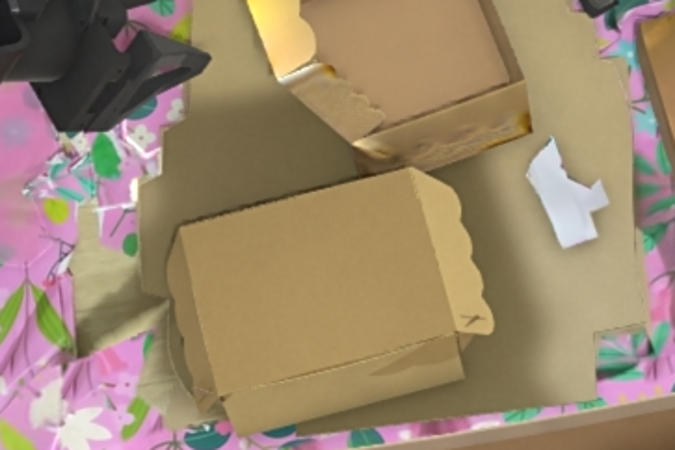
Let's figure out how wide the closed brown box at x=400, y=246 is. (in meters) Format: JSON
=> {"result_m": 0.17}
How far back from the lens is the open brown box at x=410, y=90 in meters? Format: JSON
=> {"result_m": 2.10}
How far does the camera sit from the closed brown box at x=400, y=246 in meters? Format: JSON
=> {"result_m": 1.98}
